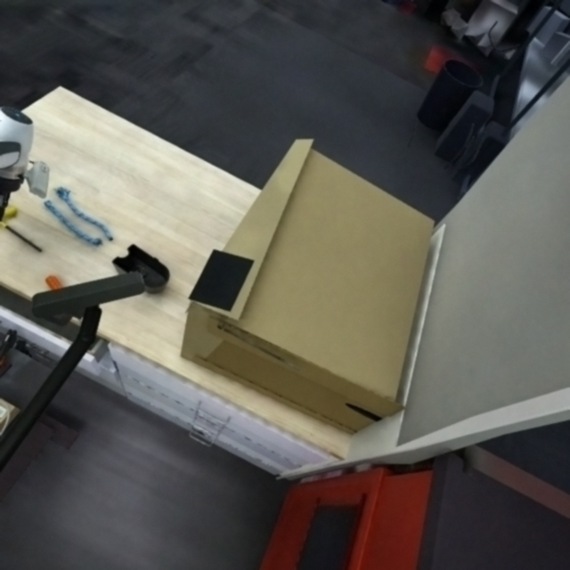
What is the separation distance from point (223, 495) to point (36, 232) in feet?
4.440

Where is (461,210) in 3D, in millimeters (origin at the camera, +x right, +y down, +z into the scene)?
(579, -244, 1255)

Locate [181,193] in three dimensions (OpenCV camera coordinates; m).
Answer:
(-0.398, -0.350, 1.470)

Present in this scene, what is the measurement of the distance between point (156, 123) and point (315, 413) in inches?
99.32

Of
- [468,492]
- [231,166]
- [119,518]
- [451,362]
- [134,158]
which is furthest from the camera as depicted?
[231,166]

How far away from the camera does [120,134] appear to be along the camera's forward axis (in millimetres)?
1538

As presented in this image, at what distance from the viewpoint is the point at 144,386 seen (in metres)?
1.421

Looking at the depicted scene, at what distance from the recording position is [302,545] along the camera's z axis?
124.3cm

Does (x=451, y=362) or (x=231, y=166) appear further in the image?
(x=231, y=166)

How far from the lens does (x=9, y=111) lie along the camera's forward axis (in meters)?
0.957

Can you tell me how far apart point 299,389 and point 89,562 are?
4.080 feet

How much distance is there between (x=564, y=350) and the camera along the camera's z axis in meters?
0.564

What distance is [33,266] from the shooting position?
3.865 ft

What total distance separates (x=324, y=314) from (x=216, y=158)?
2149mm

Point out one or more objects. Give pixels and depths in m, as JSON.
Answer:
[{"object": "blue rope", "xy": [67, 200], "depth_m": 1.308}, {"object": "brown cardboard box", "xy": [329, 267], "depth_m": 1.079}, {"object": "black bin", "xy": [160, 274], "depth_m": 1.273}, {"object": "drawer", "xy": [141, 401], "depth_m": 1.665}]

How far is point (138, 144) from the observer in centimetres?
153.5

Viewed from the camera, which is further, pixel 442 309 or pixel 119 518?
pixel 119 518

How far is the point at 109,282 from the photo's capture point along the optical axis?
66.1 centimetres
